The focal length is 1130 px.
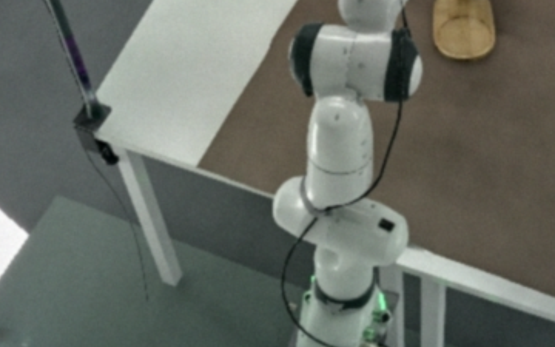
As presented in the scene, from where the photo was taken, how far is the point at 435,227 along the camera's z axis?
2267 mm

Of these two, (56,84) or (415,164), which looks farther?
(56,84)

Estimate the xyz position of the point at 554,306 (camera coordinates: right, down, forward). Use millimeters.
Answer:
(531, 255, 2148)

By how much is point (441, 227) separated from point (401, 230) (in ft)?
1.031

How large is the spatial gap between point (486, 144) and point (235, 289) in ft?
3.240

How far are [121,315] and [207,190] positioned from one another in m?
0.449

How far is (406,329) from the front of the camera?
2.975 m

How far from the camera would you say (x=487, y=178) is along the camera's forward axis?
7.634 feet

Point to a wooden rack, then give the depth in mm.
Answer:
[466,19], 2559 mm

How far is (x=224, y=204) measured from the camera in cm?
325.7

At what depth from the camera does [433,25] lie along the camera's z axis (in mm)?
2556

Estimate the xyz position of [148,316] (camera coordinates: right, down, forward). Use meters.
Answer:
(-0.347, 0.387, 3.076)

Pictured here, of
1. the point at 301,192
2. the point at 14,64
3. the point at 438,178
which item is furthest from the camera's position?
the point at 14,64

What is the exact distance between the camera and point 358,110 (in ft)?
5.922

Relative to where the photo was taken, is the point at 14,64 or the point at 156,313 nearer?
the point at 156,313

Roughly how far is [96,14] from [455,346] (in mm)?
1635

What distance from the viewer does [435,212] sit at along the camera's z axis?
228.5 centimetres

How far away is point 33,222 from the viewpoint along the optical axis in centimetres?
328.8
